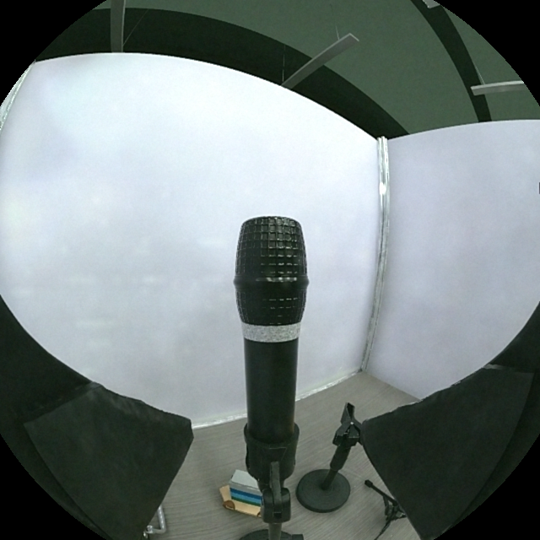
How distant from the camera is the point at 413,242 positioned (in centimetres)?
63.5

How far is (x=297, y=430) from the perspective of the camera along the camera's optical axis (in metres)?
0.125

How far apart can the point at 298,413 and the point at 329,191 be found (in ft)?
2.123

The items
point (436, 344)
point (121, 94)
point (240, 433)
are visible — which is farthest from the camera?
point (436, 344)

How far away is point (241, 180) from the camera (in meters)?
0.458

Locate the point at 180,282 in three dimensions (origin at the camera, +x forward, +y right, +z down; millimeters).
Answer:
(421, -183, 25)

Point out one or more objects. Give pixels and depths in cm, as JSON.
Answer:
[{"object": "black tripod stand", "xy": [368, 483], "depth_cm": 25.4}, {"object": "short black microphone stand", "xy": [321, 483], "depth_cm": 26.9}, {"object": "tall black microphone stand", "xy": [261, 469], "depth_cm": 10.7}]

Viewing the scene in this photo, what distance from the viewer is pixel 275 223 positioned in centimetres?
11.5

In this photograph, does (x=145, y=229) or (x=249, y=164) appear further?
(x=249, y=164)

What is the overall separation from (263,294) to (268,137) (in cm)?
49.7

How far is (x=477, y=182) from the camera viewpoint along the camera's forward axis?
0.406 meters

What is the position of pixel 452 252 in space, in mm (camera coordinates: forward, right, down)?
(508, 568, -54)

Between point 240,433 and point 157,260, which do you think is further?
point 240,433

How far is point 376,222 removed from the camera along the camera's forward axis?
72.8 centimetres

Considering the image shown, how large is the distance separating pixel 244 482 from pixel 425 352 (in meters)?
0.673

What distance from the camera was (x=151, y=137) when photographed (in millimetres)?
342

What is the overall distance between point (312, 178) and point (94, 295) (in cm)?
59.7

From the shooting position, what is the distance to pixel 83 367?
319 millimetres
